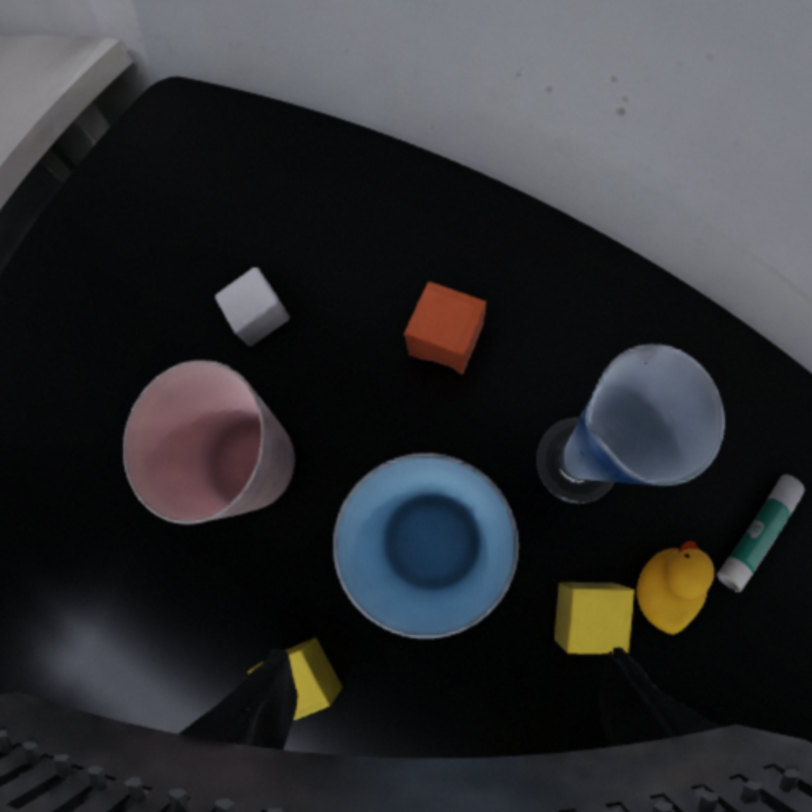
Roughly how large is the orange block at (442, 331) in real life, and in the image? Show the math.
Actual span ≈ 4.3 cm
Opposite edges: (432, 360), (457, 290)
Apparent span = √((457 - 432)² + (360 - 290)²) = 74 px
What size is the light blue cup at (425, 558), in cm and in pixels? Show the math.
Actual span ≈ 7.6 cm
Opposite edges: (425, 453), (425, 637)
Apparent span = 637 - 453 = 184 px
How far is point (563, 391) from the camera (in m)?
0.298
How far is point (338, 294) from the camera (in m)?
0.310
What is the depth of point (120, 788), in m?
0.023
